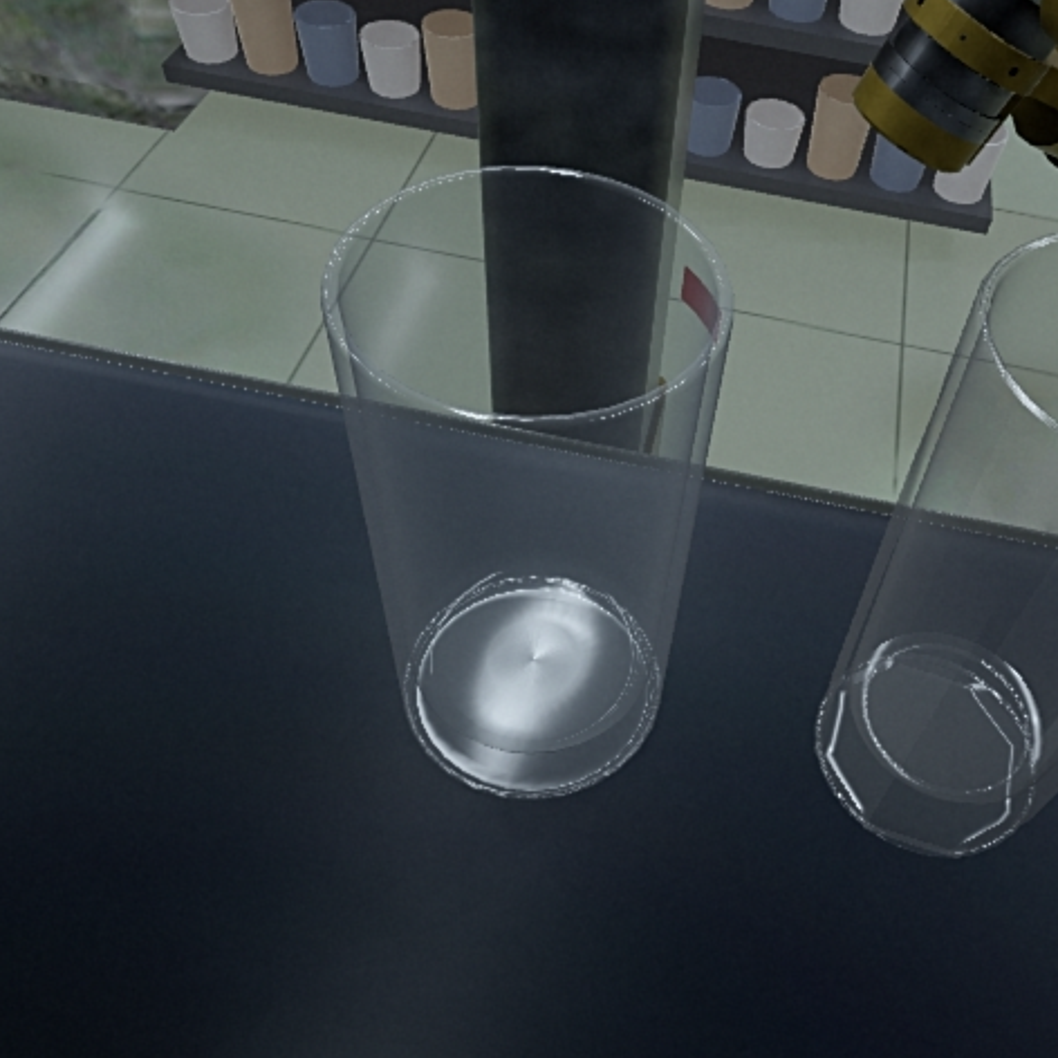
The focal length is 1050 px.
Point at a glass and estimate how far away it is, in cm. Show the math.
Position in the image: (527, 335)
Opposite edges: (499, 165), (623, 766)
Size in the image = √((623 − 499)² + (766 − 165)²) = 614 px
Physical size ≈ 14.1 cm
Distance from the camera = focal length × physical size / size in the image = 1050 × 14.1 / 614 = 24.1 cm
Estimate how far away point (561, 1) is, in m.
0.667
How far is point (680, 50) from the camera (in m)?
0.688
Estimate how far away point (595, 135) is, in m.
0.735
